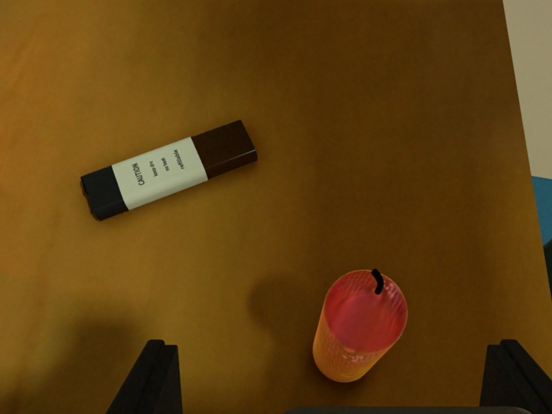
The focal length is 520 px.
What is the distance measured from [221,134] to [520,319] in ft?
0.540

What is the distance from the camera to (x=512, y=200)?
255mm

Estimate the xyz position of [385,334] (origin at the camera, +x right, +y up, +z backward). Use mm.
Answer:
(32, -38, -153)

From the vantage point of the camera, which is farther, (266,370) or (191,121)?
(191,121)

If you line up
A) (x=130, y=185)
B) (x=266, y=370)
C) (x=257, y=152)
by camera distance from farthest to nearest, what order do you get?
(x=257, y=152)
(x=130, y=185)
(x=266, y=370)

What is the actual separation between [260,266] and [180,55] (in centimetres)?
13.6

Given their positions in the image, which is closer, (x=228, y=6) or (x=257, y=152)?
(x=257, y=152)

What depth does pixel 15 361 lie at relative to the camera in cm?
22.6

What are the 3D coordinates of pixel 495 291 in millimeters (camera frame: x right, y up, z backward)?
(100, -38, -235)

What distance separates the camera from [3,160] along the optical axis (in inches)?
10.66

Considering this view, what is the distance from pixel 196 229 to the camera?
25.1 centimetres

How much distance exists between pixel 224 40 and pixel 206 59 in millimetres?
17

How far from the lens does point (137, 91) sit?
0.948ft

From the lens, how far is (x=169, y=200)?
10.19 inches

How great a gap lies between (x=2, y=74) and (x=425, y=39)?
0.793 ft

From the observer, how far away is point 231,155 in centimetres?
25.6

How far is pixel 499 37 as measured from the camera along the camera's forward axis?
301mm
